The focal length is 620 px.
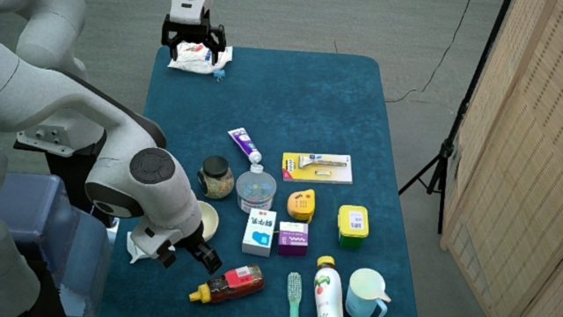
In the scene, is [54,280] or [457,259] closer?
[54,280]

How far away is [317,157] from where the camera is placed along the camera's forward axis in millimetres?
1696

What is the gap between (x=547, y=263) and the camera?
5.969 ft

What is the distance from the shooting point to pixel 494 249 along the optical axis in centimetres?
207.3

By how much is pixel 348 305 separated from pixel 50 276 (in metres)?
0.68

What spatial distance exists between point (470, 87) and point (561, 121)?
437 mm

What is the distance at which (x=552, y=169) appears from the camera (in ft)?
5.68

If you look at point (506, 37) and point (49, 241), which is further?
point (506, 37)

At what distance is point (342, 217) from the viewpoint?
1489 mm

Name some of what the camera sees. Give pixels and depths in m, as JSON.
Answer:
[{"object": "green brush", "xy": [296, 284], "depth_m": 1.425}, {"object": "white drink bottle", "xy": [331, 284], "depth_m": 1.371}, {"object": "black stand", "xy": [442, 165], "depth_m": 2.350}, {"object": "honey bottle", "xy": [252, 273], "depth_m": 1.391}, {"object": "razor pack", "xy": [334, 165], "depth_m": 1.679}]

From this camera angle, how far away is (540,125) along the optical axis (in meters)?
1.75

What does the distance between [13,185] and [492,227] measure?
147.1 centimetres

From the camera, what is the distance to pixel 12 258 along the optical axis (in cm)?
124.2

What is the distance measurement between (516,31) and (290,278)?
1.06 m

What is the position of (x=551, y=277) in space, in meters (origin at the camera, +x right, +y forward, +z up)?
(0.781, 1.801, -0.345)

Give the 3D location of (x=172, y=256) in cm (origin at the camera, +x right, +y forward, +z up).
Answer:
(-19.2, 109.9, -17.3)

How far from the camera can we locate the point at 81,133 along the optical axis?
1625mm

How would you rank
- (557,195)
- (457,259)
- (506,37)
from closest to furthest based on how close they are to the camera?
1. (557,195)
2. (506,37)
3. (457,259)
